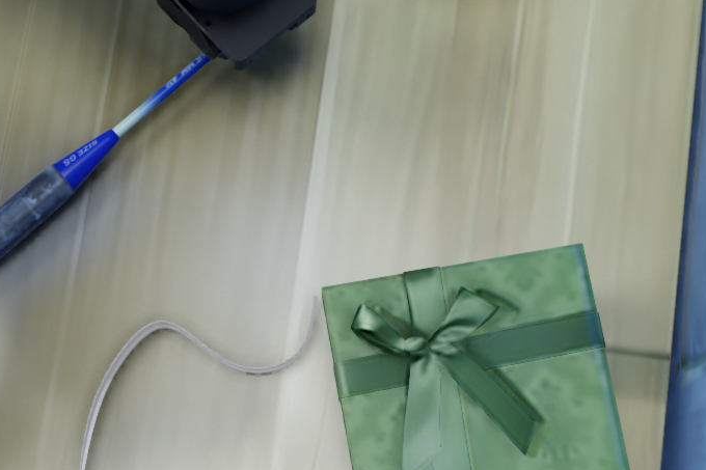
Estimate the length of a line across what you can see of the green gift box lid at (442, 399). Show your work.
True span ≈ 15.5 cm
Edge pixels: (343, 418), (609, 369)
Span in the image = √((609 − 343)² + (418 − 369)²) = 270 px
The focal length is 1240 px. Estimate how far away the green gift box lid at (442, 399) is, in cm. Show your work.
Distance = focal length × true span / span in the image = 1240 × 15.5 / 270 = 71.2 cm
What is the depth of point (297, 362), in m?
0.81
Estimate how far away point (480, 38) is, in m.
0.84
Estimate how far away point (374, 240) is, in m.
0.82
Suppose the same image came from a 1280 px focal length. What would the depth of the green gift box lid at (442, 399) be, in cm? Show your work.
Distance = focal length × true span / span in the image = 1280 × 15.5 / 270 = 73.5 cm
